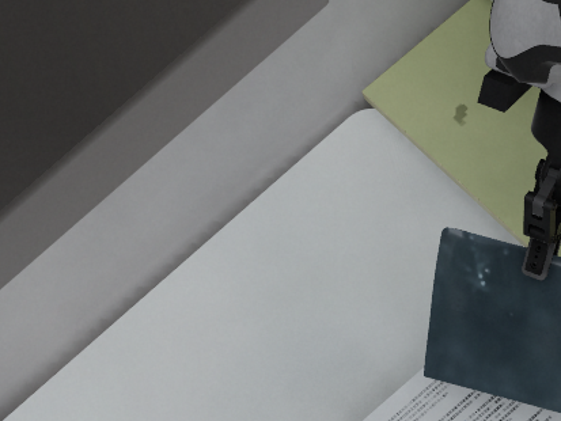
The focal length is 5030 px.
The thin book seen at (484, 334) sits four hundred thirty-three centimetres from the camera.
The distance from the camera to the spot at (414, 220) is four hundred sixty-two centimetres.
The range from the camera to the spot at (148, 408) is four hundred fifty-nine centimetres.
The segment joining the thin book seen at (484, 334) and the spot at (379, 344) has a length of twenty-five centimetres.
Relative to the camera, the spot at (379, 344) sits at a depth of four hundred fifty-seven centimetres.
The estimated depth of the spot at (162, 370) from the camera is four hundred sixty centimetres.
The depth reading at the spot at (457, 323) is four hundred thirty-four centimetres.
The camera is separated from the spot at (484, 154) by four hundred sixty-two centimetres.
